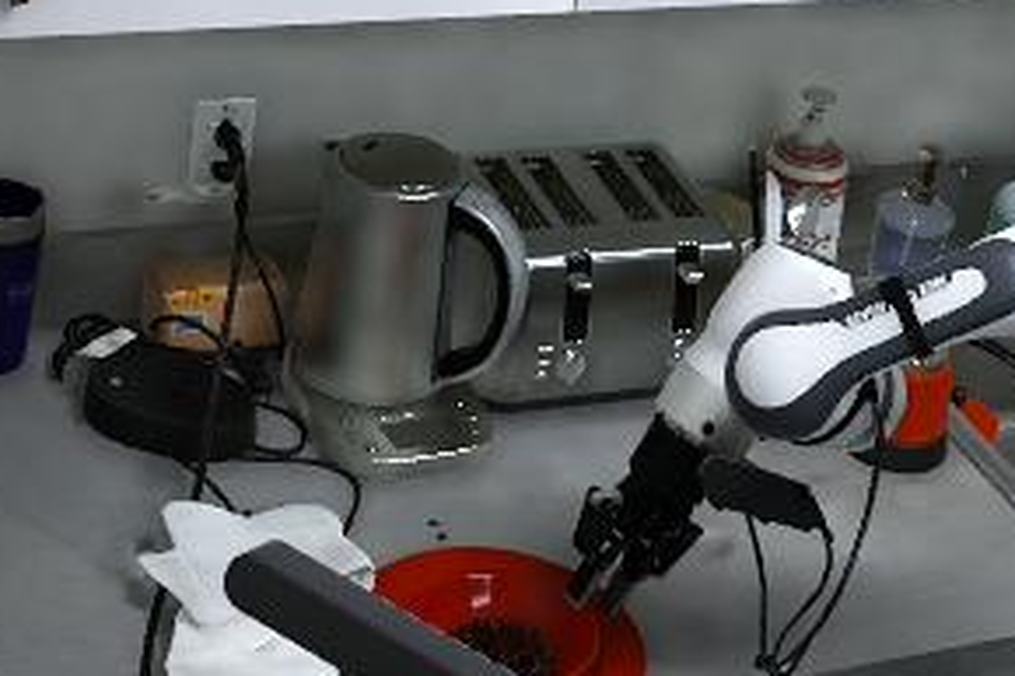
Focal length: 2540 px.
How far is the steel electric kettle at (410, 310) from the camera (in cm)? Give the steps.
True size ≈ 25.2 cm
Edge pixels: (397, 405), (434, 140)
Size in pixels = √((434 − 397)² + (405 − 140)²) = 268 px
Distance from the camera = focal length × true size ÷ size in pixels = 2540 × 25.2 ÷ 268 = 238.8 cm
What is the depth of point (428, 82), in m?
2.544
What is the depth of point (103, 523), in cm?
220.4
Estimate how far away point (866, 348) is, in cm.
193.5
